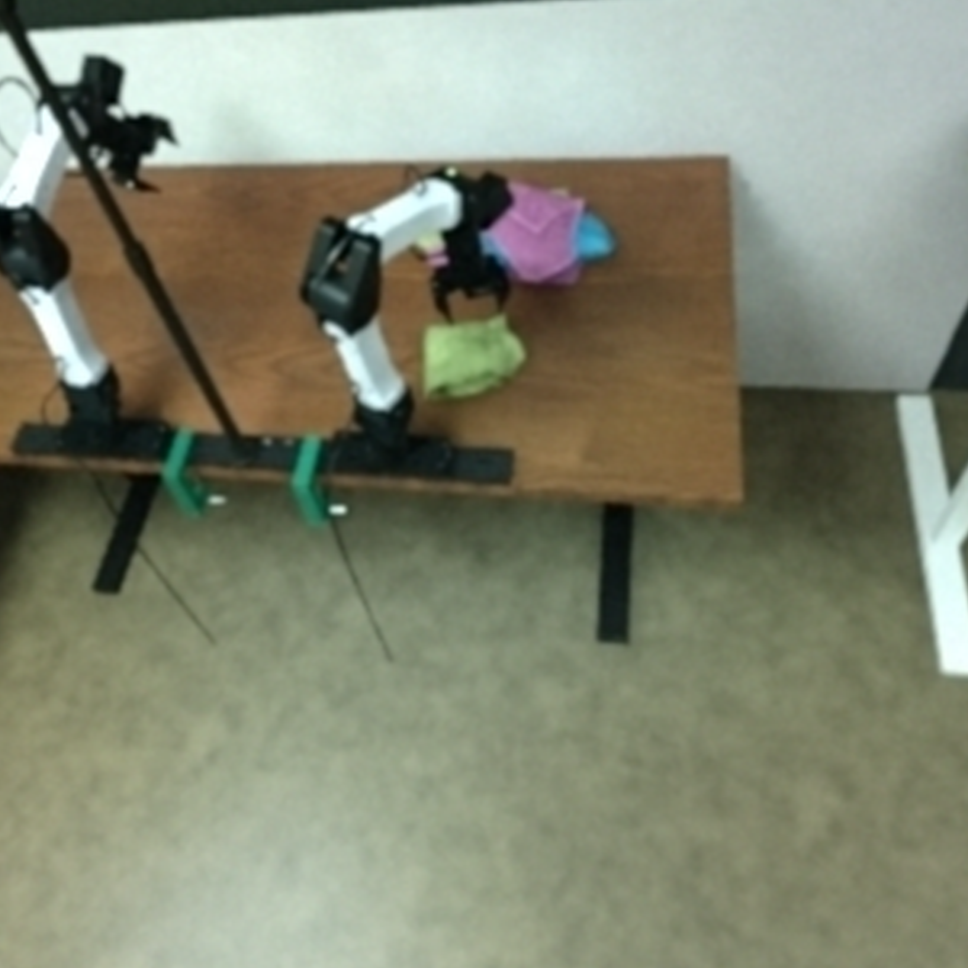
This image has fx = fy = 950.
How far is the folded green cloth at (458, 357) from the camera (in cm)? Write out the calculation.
Physical size ~ 17.0 cm
Endpoints: (424, 364), (520, 347)
Size in the image = sqrt((520 - 424)**2 + (364 - 347)**2) = 97 px
Distance = focal length * physical size / size in the image = 950 * 17.0 / 97 = 166.5 cm
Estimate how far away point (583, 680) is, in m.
2.070
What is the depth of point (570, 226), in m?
1.760
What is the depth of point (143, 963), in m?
1.883
